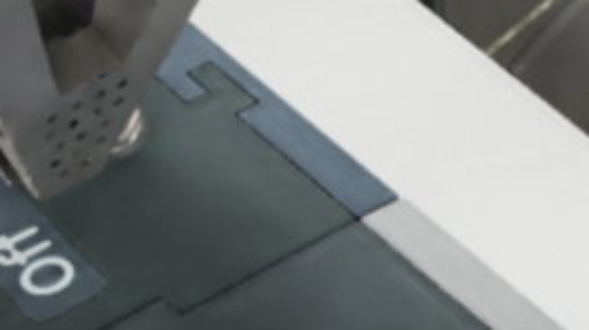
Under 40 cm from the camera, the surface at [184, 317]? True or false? True.
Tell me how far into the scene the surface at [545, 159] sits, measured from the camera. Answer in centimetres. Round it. 44 cm.
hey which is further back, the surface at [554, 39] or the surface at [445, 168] The surface at [554, 39].
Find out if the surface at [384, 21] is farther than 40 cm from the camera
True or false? True.
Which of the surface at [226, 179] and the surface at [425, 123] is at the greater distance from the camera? The surface at [425, 123].
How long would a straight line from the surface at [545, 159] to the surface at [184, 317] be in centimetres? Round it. 18 cm.
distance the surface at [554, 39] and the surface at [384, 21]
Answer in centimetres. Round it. 23 cm.
